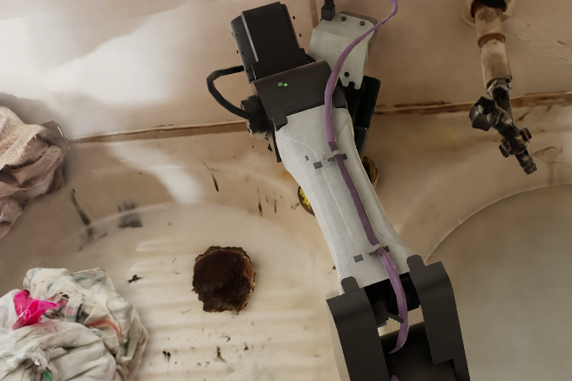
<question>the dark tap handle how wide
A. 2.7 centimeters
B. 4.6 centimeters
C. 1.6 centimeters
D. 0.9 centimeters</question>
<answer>A</answer>
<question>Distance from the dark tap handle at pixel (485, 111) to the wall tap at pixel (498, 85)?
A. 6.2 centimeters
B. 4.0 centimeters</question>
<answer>A</answer>
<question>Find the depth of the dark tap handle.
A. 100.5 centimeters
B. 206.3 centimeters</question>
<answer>A</answer>
